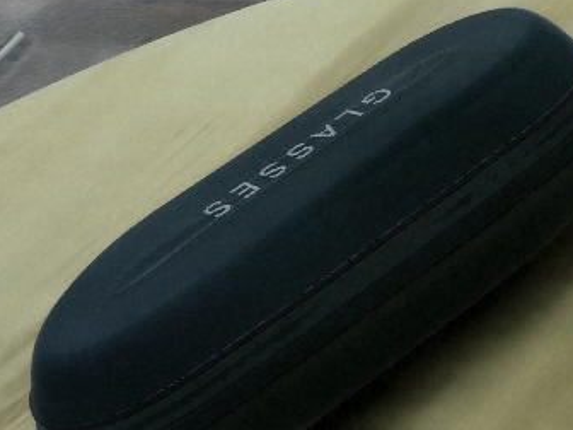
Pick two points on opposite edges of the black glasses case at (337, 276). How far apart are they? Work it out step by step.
True size ≈ 6.7 cm
Endpoints: (250, 145), (395, 363)
Apparent size = √((395 − 250)² + (363 − 145)²) = 262 px
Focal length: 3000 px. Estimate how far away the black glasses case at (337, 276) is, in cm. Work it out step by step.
Distance = focal length × true size ÷ apparent size = 3000 × 6.7 ÷ 262 = 76.7 cm
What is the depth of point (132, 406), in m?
0.70
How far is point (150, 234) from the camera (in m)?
0.74
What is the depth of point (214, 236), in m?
0.72
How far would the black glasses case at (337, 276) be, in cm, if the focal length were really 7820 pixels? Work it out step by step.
Distance = focal length × true size ÷ apparent size = 7820 × 6.7 ÷ 262 = 200.0 cm
